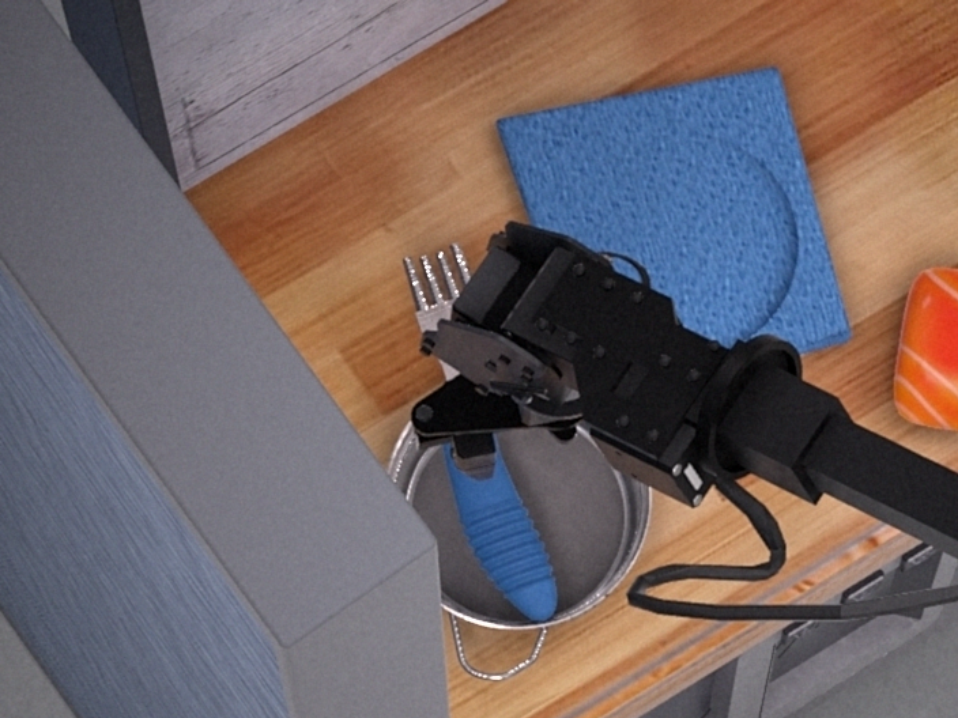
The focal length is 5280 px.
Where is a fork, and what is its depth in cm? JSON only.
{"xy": [506, 556], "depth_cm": 195.5}
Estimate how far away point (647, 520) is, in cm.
196.6
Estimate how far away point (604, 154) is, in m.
2.027
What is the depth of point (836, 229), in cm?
203.0
